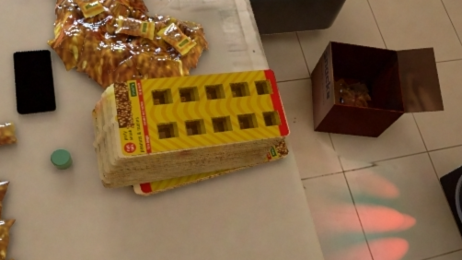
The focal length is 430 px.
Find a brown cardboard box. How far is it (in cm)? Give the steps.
Position in the image: (388, 74)
Edges: (312, 86), (441, 94)
Span in the image = sqrt((441 - 312)^2 + (94 - 86)^2) = 129 px
Actual span ≈ 54.1 cm
Depth = focal length * actual span / span in the image = 430 * 54.1 / 129 = 180.3 cm
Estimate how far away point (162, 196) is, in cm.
90.4
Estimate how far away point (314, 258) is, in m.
0.923
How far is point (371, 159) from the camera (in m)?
1.913
